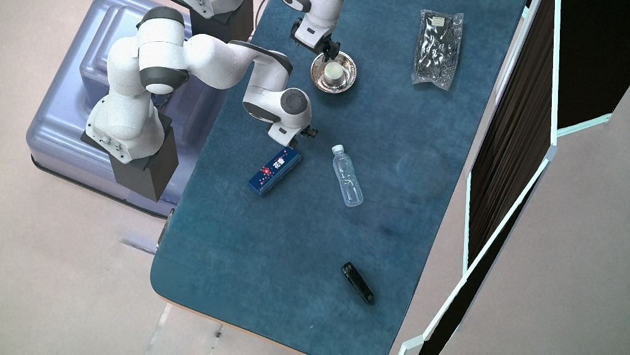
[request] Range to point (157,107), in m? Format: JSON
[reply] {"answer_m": 4.65}
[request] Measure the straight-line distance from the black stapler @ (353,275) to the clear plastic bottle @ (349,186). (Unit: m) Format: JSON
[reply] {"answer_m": 0.26}
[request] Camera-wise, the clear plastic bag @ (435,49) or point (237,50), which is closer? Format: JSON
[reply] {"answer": "point (237,50)"}
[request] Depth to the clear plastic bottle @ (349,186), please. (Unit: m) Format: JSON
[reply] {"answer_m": 4.40}
